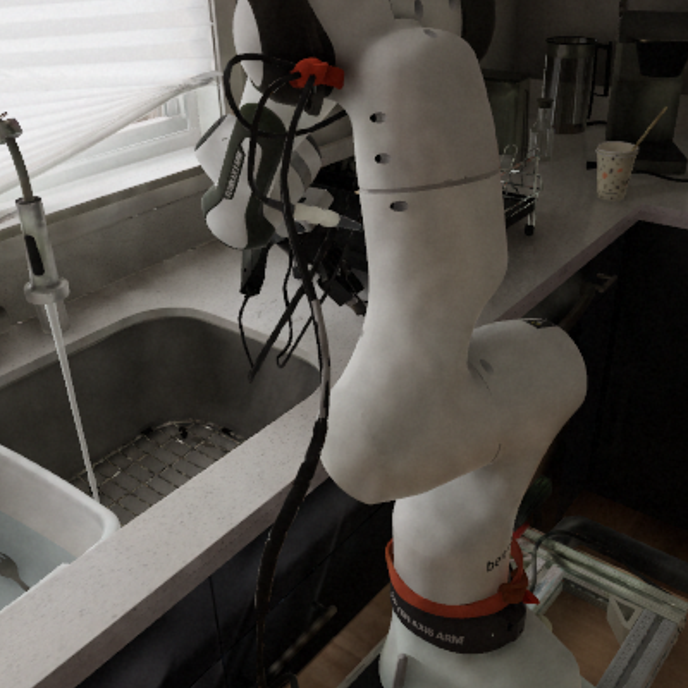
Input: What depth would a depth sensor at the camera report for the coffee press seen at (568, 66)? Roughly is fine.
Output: The camera is 2.1 m from the coffee press seen at (568, 66).
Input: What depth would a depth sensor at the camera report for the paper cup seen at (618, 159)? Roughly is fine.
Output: The camera is 1.6 m from the paper cup seen at (618, 159).
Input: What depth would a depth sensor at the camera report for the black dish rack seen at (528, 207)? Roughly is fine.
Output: The camera is 1.5 m from the black dish rack seen at (528, 207).
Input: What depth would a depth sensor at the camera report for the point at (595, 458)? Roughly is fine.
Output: The camera is 2.1 m from the point at (595, 458).
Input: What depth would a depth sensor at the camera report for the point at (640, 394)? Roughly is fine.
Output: The camera is 1.9 m from the point at (640, 394).
